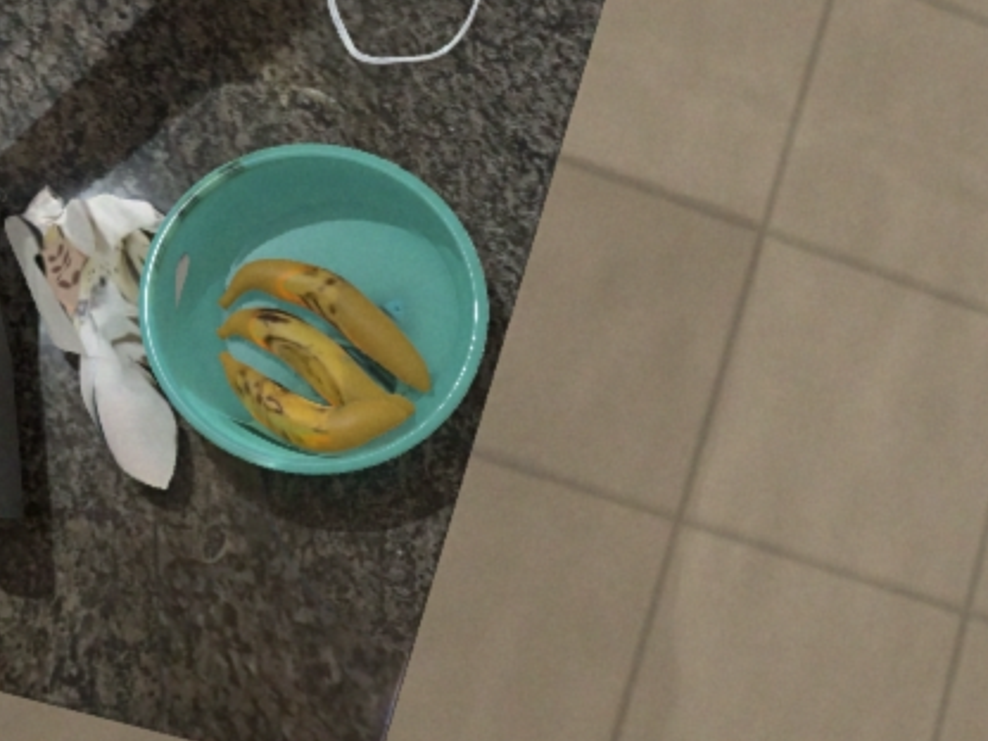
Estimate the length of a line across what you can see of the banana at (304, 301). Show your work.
Real span ≈ 15.4 cm
Opposite edges: (236, 273), (415, 347)
Apparent span = √((415 − 236)² + (347 − 273)²) = 194 px
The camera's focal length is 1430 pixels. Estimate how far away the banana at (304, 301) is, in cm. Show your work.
Depth = focal length × real span / apparent span = 1430 × 15.4 / 194 = 113.5 cm
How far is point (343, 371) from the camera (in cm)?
114.6
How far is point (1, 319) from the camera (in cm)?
112.5
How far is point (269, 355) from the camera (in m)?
1.17
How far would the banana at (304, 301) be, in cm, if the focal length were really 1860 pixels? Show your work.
Depth = focal length × real span / apparent span = 1860 × 15.4 / 194 = 147.6 cm
